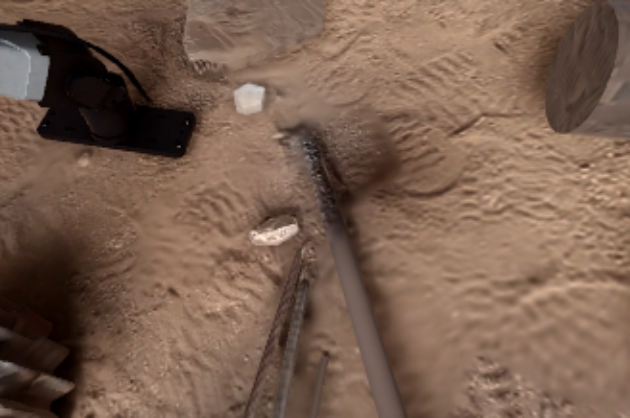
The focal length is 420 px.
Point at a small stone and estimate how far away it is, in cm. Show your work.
Position in the image: (277, 227)
Edges: (249, 230), (297, 230)
Apparent size = 297 − 249 = 48 px
Physical size ≈ 5.2 cm
Depth = focal length × physical size / apparent size = 420 × 5.2 / 48 = 45.5 cm
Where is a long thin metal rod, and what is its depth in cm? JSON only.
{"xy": [388, 392], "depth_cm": 32.4}
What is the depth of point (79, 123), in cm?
54.7
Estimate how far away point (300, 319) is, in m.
0.391
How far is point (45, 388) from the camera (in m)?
0.360
